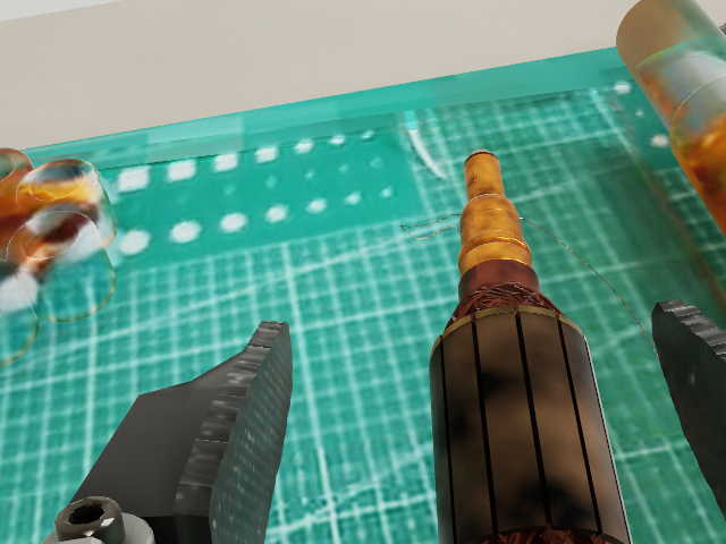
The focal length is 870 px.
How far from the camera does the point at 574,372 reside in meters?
0.158

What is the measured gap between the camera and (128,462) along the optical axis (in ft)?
0.290

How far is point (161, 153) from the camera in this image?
26.5cm

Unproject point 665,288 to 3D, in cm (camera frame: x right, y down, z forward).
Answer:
(7.2, 0.4, 20.9)

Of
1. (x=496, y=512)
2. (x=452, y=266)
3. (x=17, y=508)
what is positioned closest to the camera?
(x=496, y=512)

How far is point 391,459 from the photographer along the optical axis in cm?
18.2

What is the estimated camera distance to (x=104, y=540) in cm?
7.1

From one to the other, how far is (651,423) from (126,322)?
4.95 inches

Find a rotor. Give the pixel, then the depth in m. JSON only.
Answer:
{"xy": [530, 413], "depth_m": 0.150}

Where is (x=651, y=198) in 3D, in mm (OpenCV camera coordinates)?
(77, -19, 231)

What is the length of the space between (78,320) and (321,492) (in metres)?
0.082

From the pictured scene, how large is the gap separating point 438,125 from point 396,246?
2.11 inches

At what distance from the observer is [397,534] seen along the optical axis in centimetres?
17.0

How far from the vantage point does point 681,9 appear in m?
0.243

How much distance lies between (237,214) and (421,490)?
0.330 ft

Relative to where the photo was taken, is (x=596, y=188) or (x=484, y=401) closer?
(x=484, y=401)

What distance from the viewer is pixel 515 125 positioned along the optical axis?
0.850 feet

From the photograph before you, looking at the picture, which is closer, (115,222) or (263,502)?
(263,502)
